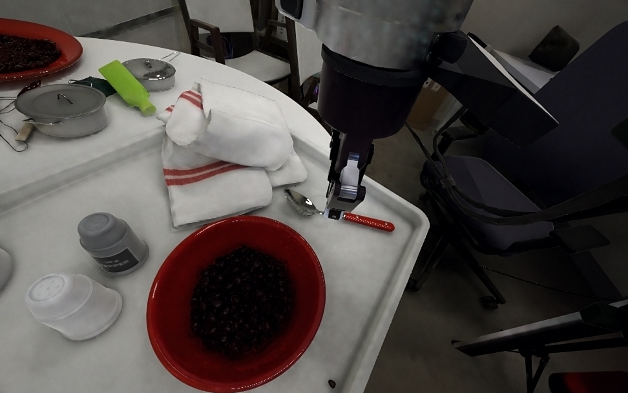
does the camera sit more than 20 inches from the point at (554, 238)
yes
Work out how far the white salt shaker at (97, 308) is from the camera's viewpoint. Spell it out.
eight inches
Do you think the white towel at (240, 159) or the point at (341, 158) is closer to the camera?
the point at (341, 158)
Does the grey pepper shaker at (112, 232) or the grey pot at (54, 127) sit farther from the camera?
the grey pot
the point at (152, 195) or the red bowl at (199, 247) nearer to camera
the red bowl at (199, 247)
Tell me the distance between the white salt shaker at (97, 308) and the grey pot at (54, 127). Spell it out.
twelve inches
For this photo, is the point at (26, 134) or the point at (12, 325) closer to the camera?
the point at (12, 325)
what is distance of the point at (264, 191) to the camera
Spell it out.
fourteen inches
